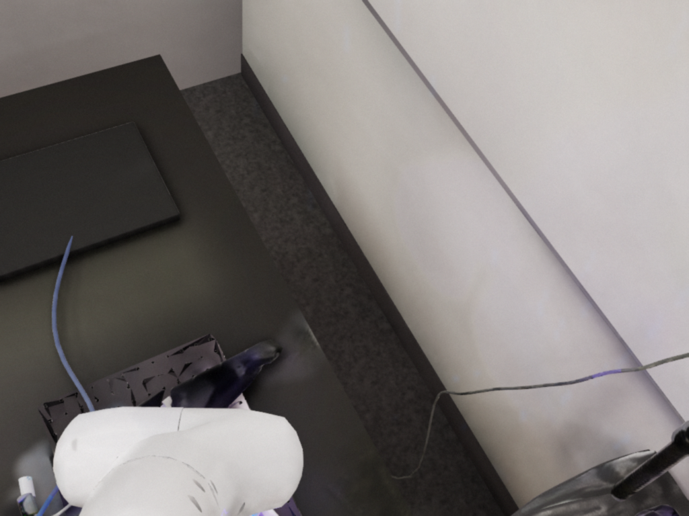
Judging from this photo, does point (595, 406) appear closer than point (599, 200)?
No

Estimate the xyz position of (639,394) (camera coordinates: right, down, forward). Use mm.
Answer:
(490, 226, 1306)

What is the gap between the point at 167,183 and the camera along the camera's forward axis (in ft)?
4.998

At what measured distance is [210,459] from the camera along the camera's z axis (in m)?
0.698

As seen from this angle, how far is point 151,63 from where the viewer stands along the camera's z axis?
1.689 metres

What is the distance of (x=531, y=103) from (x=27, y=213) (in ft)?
2.983

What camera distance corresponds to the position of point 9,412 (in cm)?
125.1

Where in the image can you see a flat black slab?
[68, 187]

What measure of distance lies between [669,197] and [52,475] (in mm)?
996

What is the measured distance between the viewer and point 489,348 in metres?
1.735

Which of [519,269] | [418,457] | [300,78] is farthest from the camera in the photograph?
[300,78]

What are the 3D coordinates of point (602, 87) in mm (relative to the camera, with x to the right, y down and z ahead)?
(371, -245, 1132)

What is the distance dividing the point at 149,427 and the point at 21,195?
81.9 centimetres

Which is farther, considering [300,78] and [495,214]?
[300,78]

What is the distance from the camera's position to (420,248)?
187.9cm

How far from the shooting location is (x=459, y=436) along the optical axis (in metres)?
2.048

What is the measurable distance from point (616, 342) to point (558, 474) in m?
0.458

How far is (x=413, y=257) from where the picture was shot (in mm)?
1934
